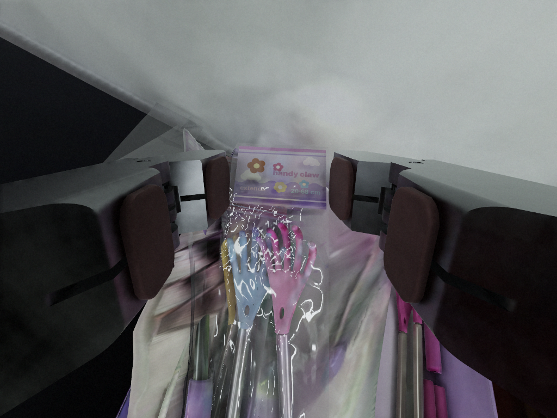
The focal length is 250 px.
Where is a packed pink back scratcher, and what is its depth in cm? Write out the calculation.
Location: (292, 346)
Edges: (233, 280), (328, 280)
Size in the image = 328 - 233 = 95 px
Physical size ≈ 5.5 cm
Distance from the camera = focal length · physical size / size in the image = 250 · 5.5 / 95 = 14.5 cm
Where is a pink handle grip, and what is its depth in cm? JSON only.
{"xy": [429, 405], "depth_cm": 22.5}
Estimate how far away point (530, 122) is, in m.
0.171
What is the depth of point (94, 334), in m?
0.054
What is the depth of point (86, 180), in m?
0.061
